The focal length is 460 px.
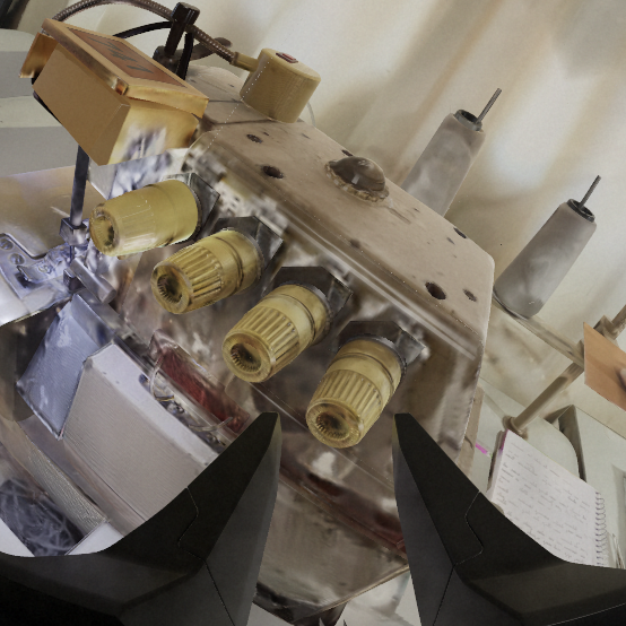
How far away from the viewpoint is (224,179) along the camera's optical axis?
161 millimetres

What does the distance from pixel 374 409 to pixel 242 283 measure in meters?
0.059

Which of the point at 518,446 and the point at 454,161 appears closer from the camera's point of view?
the point at 454,161

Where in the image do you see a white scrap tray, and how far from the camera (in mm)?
[57, 485], 247 mm

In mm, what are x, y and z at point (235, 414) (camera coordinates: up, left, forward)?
(-44, 33, 194)

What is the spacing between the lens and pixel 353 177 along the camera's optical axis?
19.0 centimetres

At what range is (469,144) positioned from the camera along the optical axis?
1.171ft

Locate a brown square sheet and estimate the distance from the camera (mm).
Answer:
(613,365), 326 mm

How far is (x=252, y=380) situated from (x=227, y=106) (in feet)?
0.436

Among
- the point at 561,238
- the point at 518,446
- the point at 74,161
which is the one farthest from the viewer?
the point at 74,161

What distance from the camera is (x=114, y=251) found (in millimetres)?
135

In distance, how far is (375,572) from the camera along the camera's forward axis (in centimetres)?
19.9

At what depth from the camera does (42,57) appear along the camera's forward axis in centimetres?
13.8

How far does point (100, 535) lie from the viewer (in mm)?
223

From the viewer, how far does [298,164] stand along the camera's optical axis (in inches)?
7.28

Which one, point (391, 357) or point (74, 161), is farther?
point (74, 161)

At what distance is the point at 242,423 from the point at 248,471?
0.110 meters

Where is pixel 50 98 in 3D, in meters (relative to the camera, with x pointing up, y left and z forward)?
(0.072, 0.098, 0.136)

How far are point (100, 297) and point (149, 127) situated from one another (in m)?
0.086
